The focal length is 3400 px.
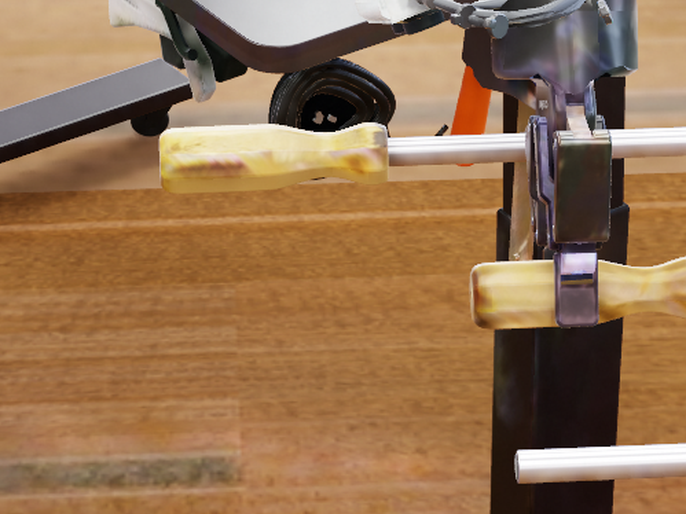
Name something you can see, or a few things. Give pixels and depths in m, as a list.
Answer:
- foosball rod (253, 160): 1.841 m

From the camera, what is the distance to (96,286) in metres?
3.242

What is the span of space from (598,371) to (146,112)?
1067 millimetres

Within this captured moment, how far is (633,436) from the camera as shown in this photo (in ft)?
9.927

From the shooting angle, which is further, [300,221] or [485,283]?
[300,221]

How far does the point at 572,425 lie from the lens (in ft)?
8.066

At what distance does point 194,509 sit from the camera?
293.9 cm

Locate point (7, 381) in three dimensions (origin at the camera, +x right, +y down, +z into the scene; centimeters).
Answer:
(-30.7, 11.4, 310.7)

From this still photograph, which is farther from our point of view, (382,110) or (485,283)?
(382,110)

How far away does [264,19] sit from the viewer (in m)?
2.069

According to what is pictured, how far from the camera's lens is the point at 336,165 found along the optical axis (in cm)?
184.9

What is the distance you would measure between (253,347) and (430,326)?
0.168 meters

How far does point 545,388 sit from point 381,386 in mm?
680

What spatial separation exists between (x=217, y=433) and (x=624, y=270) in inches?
52.53

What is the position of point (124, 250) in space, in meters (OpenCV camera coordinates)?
(-0.212, -0.006, 3.295)

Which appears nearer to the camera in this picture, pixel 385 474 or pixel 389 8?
pixel 389 8

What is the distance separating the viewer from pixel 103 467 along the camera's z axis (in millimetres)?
2992

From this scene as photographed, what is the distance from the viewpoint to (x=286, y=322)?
10.454 ft
